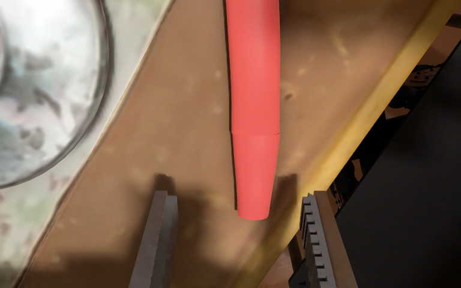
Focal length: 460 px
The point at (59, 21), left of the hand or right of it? Left
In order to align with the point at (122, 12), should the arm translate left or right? Left
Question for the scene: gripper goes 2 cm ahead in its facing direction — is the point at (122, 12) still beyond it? Yes
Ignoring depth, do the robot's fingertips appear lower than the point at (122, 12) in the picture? Yes
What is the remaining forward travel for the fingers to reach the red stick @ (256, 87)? 2.5 cm
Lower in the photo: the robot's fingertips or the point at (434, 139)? The robot's fingertips
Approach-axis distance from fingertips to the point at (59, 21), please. 0.7 cm
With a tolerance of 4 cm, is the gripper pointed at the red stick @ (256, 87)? Yes
